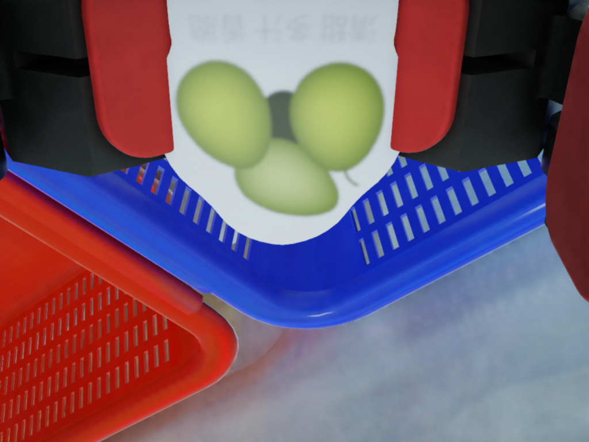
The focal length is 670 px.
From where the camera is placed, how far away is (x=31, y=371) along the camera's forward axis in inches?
15.99

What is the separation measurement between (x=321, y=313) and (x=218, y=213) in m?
0.169

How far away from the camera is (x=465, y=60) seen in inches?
4.58

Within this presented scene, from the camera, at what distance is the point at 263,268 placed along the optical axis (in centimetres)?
28.7

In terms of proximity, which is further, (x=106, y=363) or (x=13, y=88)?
(x=106, y=363)

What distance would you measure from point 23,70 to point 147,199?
141mm

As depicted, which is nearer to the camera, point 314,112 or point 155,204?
point 314,112

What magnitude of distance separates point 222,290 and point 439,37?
183 mm

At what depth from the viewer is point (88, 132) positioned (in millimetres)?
110

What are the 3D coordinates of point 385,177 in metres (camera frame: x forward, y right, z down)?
(0.297, 0.040, -0.019)

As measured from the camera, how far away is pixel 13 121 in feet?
0.378

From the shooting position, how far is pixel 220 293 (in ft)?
0.899

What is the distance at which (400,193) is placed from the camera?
28.8 cm

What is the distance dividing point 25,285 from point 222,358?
185 millimetres

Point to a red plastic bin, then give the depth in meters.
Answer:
(28, 260), 0.413 meters

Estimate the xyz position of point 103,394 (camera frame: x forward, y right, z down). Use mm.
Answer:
(355, -101, 91)

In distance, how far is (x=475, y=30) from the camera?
0.106m

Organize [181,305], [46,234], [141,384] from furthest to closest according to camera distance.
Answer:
[141,384] → [181,305] → [46,234]
